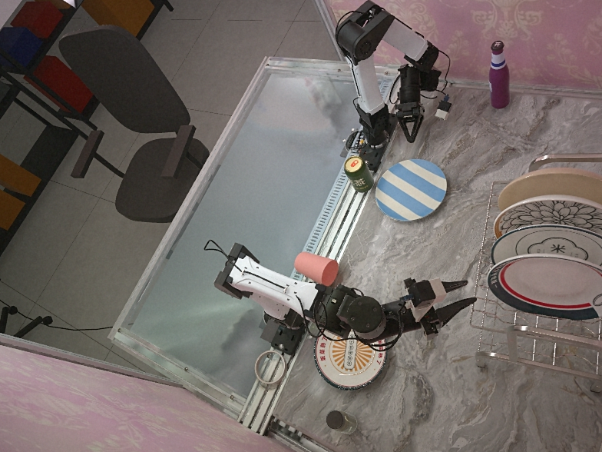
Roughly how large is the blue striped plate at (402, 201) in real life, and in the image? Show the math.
Actual size: about 20.2 cm
Edges: (376, 189), (446, 189)
Size in the image = 446 - 376 = 70 px
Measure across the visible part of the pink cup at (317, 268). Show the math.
Actual size: about 12.6 cm
Edges: (295, 262), (336, 274)
Size in the image = sqrt((336 - 295)^2 + (274 - 262)^2) = 43 px
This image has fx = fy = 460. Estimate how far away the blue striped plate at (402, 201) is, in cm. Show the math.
Distance = focal length * actual size / size in the image = 460 * 20.2 / 70 = 132.7 cm
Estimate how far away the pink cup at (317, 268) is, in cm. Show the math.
Distance = focal length * actual size / size in the image = 460 * 12.6 / 43 = 134.8 cm
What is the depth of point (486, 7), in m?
1.235
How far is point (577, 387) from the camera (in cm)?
99.9
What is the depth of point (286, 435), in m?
1.253
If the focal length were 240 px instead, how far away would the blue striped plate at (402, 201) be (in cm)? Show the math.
Distance = focal length * actual size / size in the image = 240 * 20.2 / 70 = 69.3 cm
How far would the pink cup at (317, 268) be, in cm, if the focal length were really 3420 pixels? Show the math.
Distance = focal length * actual size / size in the image = 3420 * 12.6 / 43 = 1002.1 cm
